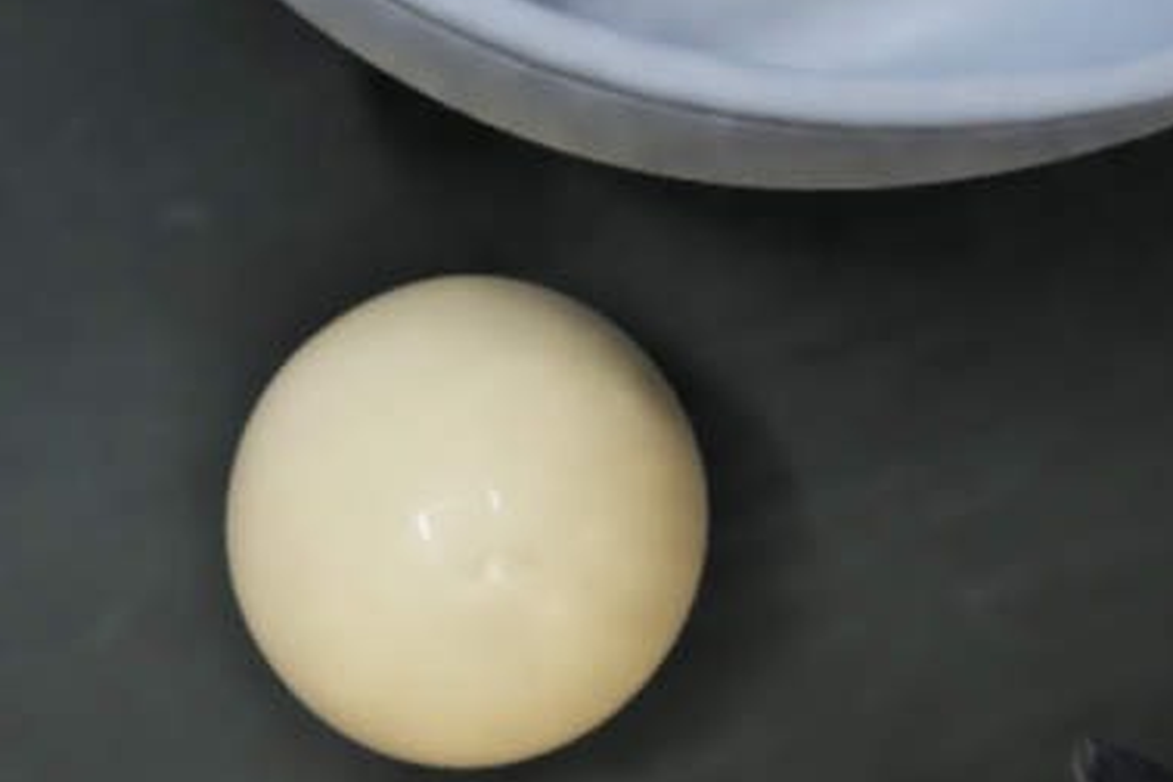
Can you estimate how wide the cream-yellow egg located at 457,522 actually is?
0.038 meters

